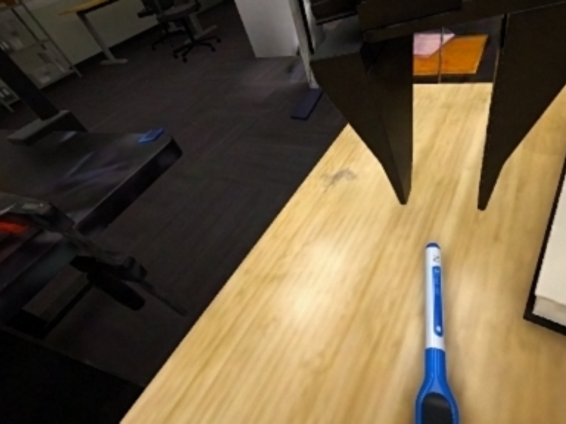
**Question:** Distance between the surface at <199, 354> and the surface at <417, 243> please
Round it.
**Answer:** roughly 18 centimetres

**Question:** Which of the surface at <372, 396> and the surface at <295, 320> is at the front, depth-wise?
**Answer:** the surface at <372, 396>

**Question:** In this picture, how far from the camera is the marker pen @ <431, 318>? Round it.
**Answer:** roughly 16 centimetres

**Question:** Work out how far the surface at <103, 167> is from the camera's viewpoint. Round it.
**Answer:** roughly 40 centimetres

**Question:** Is the surface at <24, 181> further away from the camera than the surface at <282, 284>?
**Answer:** yes

